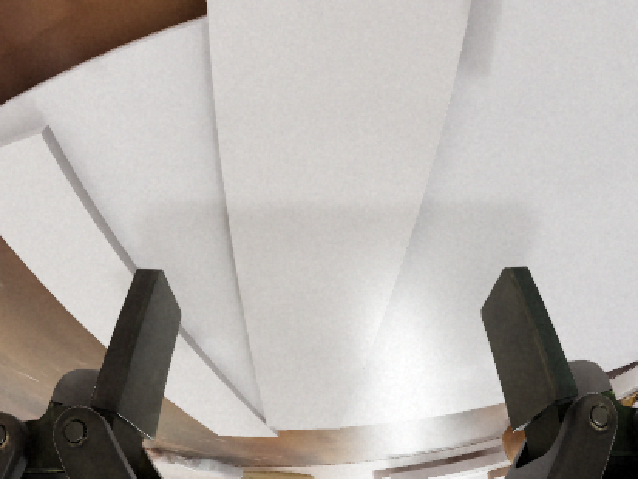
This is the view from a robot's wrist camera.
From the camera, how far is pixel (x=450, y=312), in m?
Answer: about 0.156 metres
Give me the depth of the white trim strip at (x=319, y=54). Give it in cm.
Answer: about 7.3 centimetres
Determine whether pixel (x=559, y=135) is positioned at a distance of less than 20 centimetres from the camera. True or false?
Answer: true
